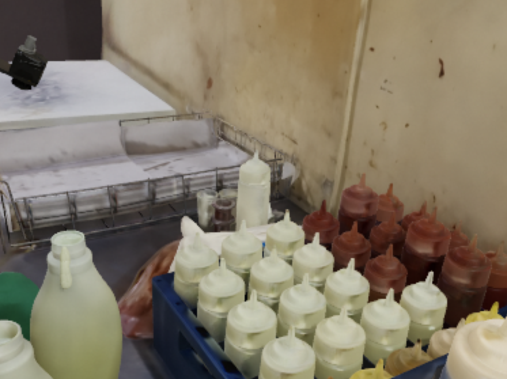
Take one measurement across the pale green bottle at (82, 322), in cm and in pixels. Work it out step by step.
Actual size ≈ 9.4 cm
Edges: (30, 322), (120, 322)
Size in the image = 120 - 30 = 90 px
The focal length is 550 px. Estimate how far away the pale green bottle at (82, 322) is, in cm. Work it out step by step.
Depth = focal length × actual size / size in the image = 550 × 9.4 / 90 = 57.4 cm
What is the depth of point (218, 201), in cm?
106.0
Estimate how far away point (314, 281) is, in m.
0.725
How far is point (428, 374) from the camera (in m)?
0.354
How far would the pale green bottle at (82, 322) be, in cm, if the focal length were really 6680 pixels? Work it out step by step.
Depth = focal length × actual size / size in the image = 6680 × 9.4 / 90 = 697.7 cm
